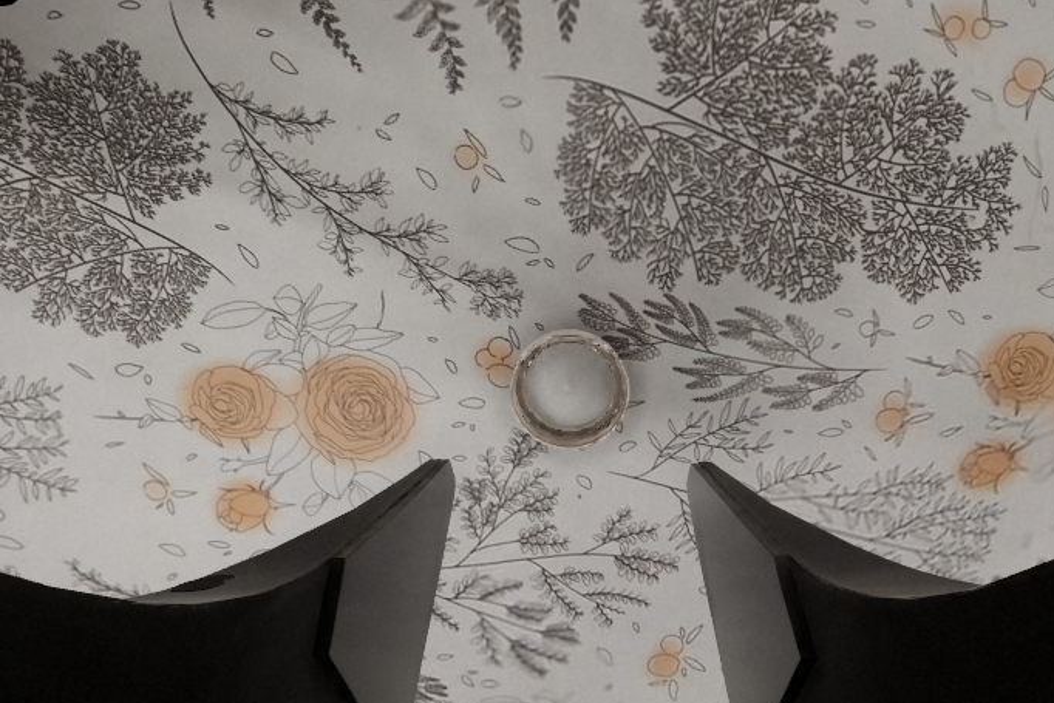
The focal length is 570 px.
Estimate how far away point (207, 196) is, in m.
0.18
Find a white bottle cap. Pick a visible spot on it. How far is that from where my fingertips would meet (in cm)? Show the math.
Where the fingertips would meet: at (571, 455), depth ~ 14.6 cm
White bottle cap: at (577, 388), depth ~ 20.1 cm
Forward = object depth - fingertip depth = 20.1 - 14.6 = 5.5 cm
Right of the fingertips ~ 0.0 cm
Down from the fingertips ~ -1.5 cm
Straight-line distance = sqrt(forward**2 + right**2 + down**2) = sqrt(5.5**2 + 0.0**2 + (-1.5)**2) = 5.7 cm
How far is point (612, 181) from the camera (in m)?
0.19
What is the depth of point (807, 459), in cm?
21.5
